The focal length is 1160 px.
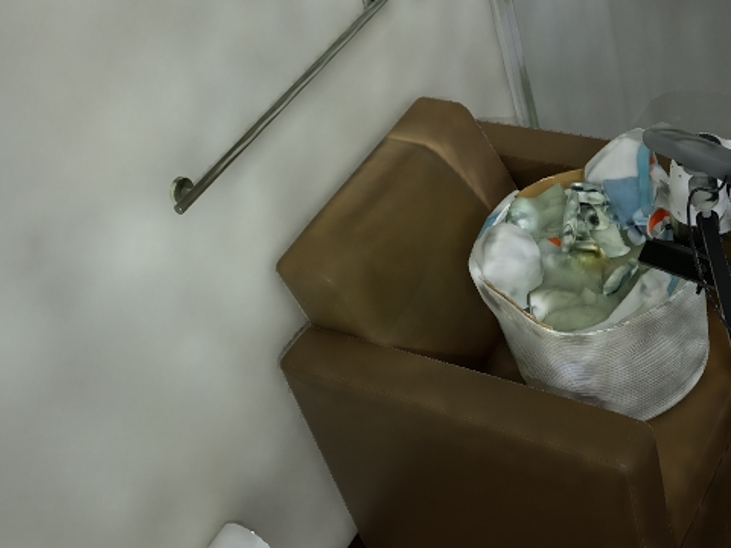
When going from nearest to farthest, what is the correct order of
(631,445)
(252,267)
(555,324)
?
(631,445) → (555,324) → (252,267)

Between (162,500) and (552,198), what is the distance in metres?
0.895

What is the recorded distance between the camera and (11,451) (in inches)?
69.36

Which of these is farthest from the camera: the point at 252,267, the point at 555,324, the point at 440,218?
the point at 440,218

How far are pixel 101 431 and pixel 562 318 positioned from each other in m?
0.799

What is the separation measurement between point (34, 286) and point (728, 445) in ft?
4.482

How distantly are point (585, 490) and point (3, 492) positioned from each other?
91.8 cm

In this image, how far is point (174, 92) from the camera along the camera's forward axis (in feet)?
6.231

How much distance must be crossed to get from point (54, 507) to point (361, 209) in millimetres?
781

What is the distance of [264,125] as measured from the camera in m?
2.031

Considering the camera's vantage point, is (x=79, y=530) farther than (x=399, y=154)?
No

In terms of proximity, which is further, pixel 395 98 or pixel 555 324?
pixel 395 98

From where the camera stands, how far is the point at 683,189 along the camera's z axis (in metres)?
1.761

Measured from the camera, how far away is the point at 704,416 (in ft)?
7.053

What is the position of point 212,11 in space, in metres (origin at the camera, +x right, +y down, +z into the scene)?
(-0.254, -0.436, 1.936)

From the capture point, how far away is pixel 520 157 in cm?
243.9

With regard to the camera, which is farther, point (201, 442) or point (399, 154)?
point (399, 154)

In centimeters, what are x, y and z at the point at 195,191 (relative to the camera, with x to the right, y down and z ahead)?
(-28.0, -13.7, 192.6)

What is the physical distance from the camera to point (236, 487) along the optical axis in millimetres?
2222

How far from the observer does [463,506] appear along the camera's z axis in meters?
2.185

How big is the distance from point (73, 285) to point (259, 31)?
567 millimetres

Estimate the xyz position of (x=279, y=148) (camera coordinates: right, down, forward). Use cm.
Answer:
(-15.8, -23.1, 214.1)

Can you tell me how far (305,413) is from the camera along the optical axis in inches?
89.59
